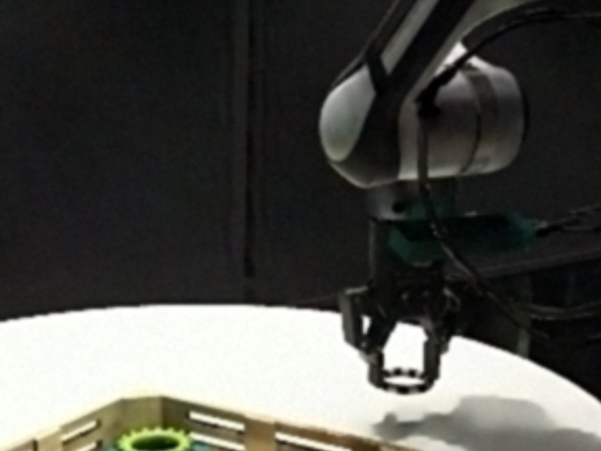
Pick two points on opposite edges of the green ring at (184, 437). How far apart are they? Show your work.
Actual size: about 6.7 cm
Edge pixels: (116, 447), (194, 447)
Size in the image = 194 - 116 = 78 px
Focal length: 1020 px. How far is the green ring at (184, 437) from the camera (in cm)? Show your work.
Distance = focal length * actual size / size in the image = 1020 * 6.7 / 78 = 87.6 cm
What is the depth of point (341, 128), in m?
0.841
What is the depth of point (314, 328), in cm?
137.3
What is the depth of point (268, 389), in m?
1.140
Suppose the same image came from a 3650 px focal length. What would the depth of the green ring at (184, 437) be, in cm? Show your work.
Distance = focal length * actual size / size in the image = 3650 * 6.7 / 78 = 313.5 cm
